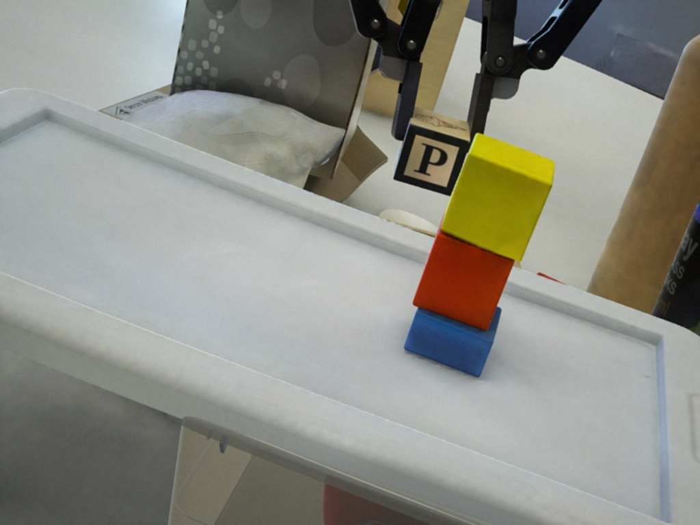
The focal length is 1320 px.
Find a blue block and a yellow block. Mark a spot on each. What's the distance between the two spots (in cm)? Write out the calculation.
Blue block: at (439, 345), depth ~ 47.8 cm
Yellow block: at (499, 212), depth ~ 45.9 cm
Offset across the image ~ 5.1 cm
Depth offset = 47.8 - 45.9 = 1.9 cm
Distance = sqrt(offset across the image**2 + depth offset**2) = sqrt(5.1**2 + 1.9**2) = 5.4 cm
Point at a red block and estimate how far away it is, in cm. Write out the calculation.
Position in the image: (474, 287)
Edges: (428, 257), (505, 285)
Apparent size = sqrt((505 - 428)**2 + (285 - 257)**2) = 82 px
Physical size ~ 2.9 cm
Depth = focal length * physical size / apparent size = 1320 * 2.9 / 82 = 46.7 cm
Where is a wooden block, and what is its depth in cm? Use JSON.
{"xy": [445, 152], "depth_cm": 61.1}
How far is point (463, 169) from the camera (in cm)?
45.6
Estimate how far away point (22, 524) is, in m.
0.52
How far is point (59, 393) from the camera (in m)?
0.61
